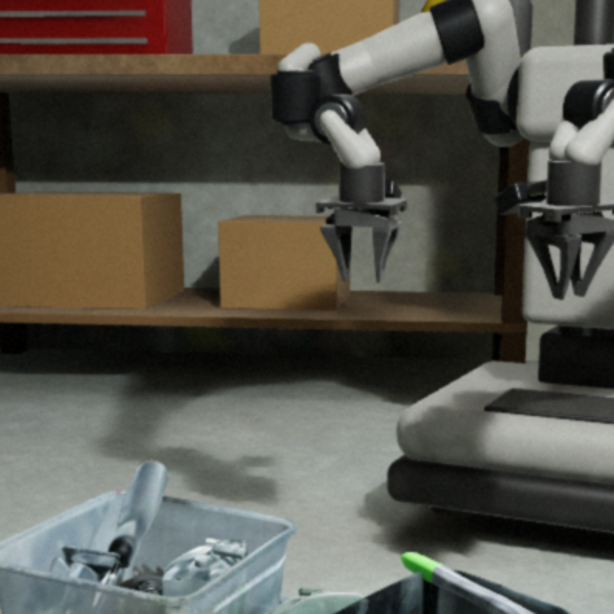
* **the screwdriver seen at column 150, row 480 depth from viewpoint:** 0.76 metres.
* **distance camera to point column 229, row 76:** 2.45 metres.
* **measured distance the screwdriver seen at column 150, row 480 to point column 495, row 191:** 2.36 metres.
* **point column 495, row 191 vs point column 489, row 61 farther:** Point column 495, row 191.
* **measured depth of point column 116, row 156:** 3.13 metres.
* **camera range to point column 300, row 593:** 0.68 metres.
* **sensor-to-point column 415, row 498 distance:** 1.54 metres.
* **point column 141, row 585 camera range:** 0.73 metres.
